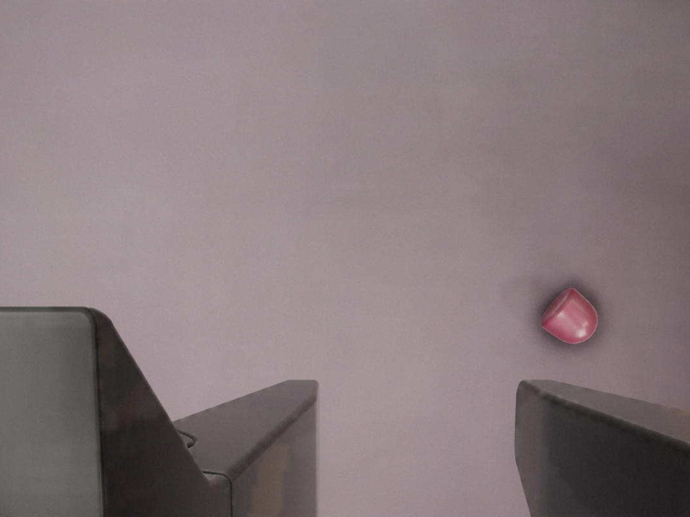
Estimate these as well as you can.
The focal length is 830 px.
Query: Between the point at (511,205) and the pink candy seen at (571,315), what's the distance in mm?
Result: About 36 mm.
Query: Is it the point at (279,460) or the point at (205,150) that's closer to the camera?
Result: The point at (279,460).
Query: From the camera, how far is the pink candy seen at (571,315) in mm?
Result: About 211 mm.
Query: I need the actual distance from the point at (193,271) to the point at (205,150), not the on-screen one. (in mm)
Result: About 35 mm.
